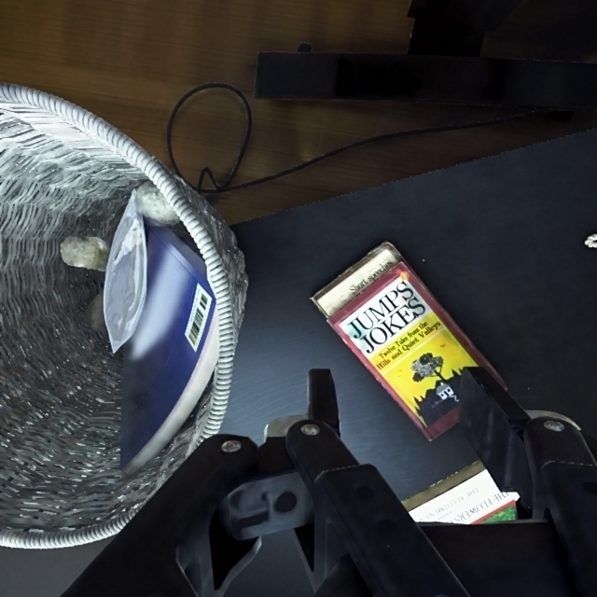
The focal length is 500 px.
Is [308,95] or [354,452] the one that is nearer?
[354,452]

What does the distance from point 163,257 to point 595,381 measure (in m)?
0.479

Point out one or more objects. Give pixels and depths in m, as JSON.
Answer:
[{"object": "yellow paperback book", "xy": [401, 351], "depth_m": 0.535}, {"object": "black cable", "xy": [225, 86], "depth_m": 0.958}]

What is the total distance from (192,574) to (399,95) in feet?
2.938

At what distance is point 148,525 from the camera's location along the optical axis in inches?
3.44

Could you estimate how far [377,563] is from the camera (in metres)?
0.073

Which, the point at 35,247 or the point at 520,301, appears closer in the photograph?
the point at 35,247

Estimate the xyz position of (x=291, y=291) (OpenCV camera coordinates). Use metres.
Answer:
(-0.008, -0.008, 0.563)

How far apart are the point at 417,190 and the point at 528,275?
15.1 cm

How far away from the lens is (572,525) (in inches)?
3.16

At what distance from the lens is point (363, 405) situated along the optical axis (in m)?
0.580

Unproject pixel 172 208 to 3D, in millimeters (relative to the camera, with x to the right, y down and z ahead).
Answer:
(-116, -82, 457)

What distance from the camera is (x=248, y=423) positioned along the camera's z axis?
59.6cm

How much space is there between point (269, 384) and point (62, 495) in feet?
0.875

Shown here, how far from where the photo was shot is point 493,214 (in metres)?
0.530

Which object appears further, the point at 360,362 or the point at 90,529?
the point at 360,362

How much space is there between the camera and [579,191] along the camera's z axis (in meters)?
0.519

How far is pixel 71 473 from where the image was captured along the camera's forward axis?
37.8 cm
